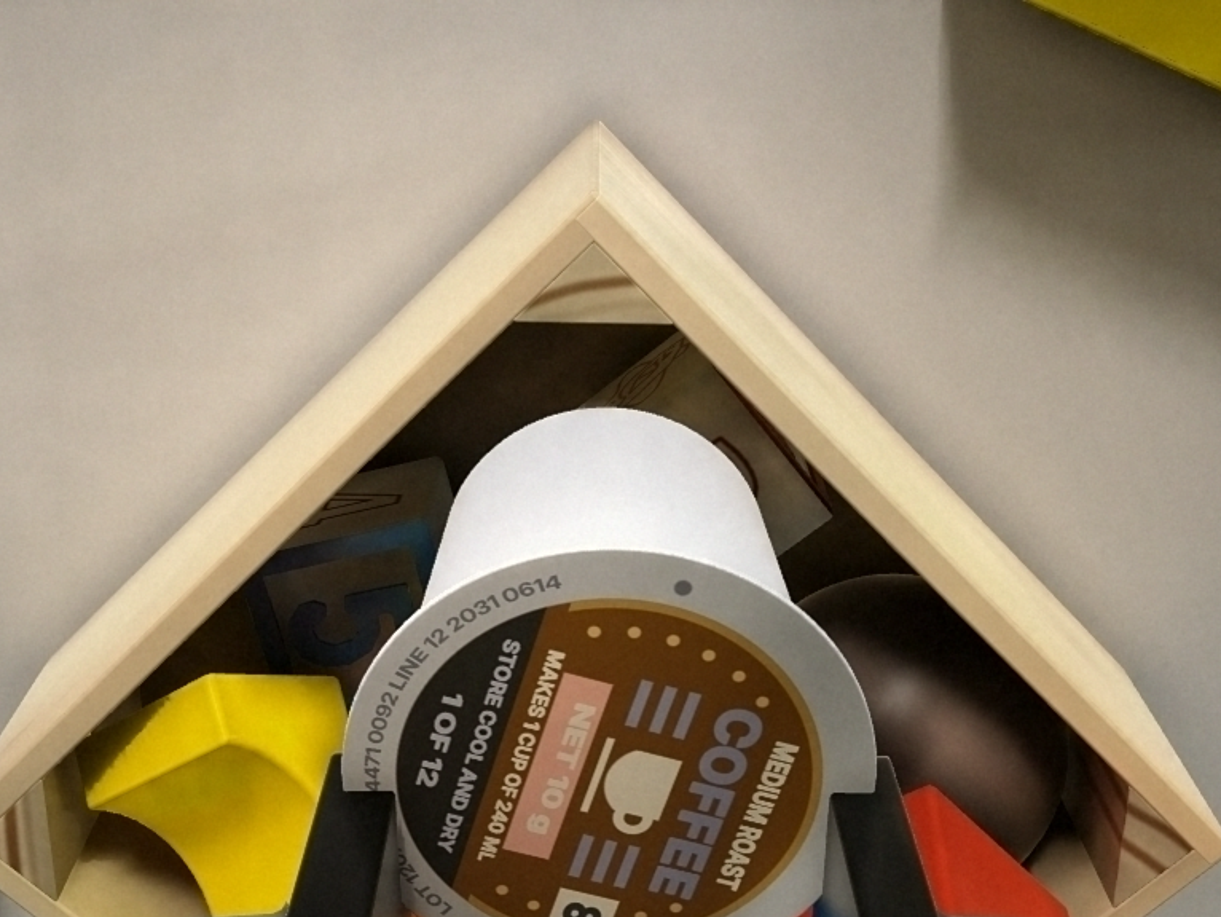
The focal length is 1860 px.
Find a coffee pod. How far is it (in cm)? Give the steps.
Position in the image: (600, 610)
Edge pixels: (397, 822), (791, 601)
Apparent size = sqrt((791 - 397)^2 + (822 - 601)^2) = 452 px
Actual size ≈ 4.3 cm
Depth = focal length * actual size / apparent size = 1860 * 4.3 / 452 = 17.7 cm
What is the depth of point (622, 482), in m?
0.18
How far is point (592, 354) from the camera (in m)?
0.29
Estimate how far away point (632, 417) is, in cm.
20.0
